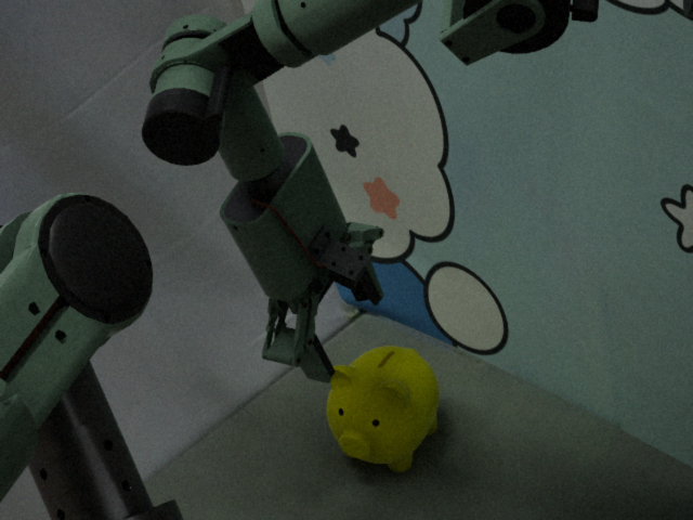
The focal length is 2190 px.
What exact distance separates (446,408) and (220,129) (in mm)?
515

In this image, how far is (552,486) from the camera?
1889mm

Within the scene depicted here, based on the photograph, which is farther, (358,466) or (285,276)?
(358,466)

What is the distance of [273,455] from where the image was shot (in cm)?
194.8

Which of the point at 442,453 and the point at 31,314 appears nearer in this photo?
the point at 31,314

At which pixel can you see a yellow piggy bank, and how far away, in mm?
(386, 418), 1866 mm

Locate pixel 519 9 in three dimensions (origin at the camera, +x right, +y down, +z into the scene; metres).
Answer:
(0.105, -0.153, 1.335)

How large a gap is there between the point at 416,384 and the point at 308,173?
0.263 m

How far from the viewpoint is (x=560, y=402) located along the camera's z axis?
1.969m

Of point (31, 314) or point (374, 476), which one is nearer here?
point (31, 314)

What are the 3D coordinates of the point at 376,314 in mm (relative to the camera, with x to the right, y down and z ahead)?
(28, 52, 2082)

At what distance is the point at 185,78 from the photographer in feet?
5.097

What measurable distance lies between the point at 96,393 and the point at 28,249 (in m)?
0.085

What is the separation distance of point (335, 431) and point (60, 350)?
0.979 metres

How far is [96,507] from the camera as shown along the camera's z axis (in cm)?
97.8

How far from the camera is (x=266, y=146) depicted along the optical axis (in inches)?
65.35

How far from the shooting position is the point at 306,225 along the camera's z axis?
1.724 meters

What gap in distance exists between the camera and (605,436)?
6.335 ft
